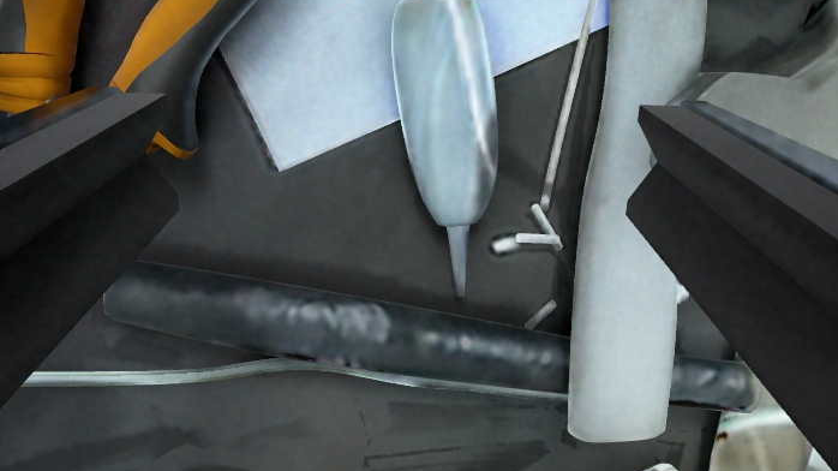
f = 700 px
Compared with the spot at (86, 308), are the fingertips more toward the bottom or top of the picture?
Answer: top
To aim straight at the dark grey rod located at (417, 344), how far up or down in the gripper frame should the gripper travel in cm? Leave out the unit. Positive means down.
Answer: 7.5
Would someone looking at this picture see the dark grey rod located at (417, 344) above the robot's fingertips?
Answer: no
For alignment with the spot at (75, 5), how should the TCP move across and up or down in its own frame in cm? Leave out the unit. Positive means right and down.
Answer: (-8.1, -2.1)
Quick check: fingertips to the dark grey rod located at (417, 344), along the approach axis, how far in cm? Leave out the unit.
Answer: 5.2
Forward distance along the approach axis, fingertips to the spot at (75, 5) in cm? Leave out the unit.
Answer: 5.5
